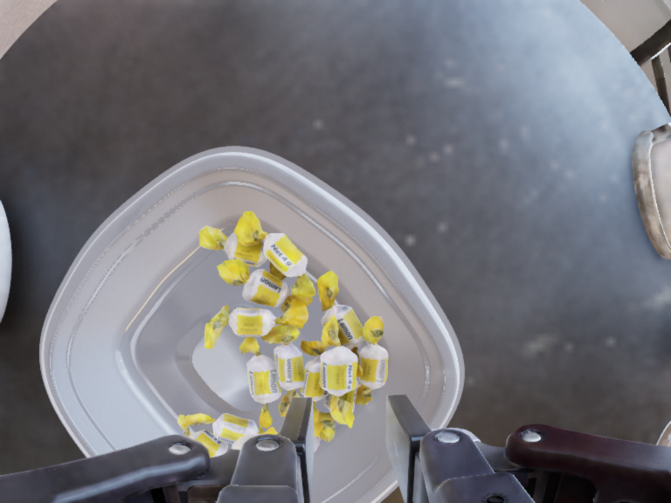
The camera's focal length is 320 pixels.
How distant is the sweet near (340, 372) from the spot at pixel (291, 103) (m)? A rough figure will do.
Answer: 0.16 meters
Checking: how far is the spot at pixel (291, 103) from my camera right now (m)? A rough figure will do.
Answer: 0.19 meters
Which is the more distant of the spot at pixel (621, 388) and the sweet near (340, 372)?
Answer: The spot at pixel (621, 388)
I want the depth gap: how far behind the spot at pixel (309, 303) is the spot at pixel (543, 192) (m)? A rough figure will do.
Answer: 0.04 meters
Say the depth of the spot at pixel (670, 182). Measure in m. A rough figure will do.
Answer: 0.20 meters
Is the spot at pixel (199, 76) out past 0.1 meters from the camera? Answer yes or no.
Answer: Yes
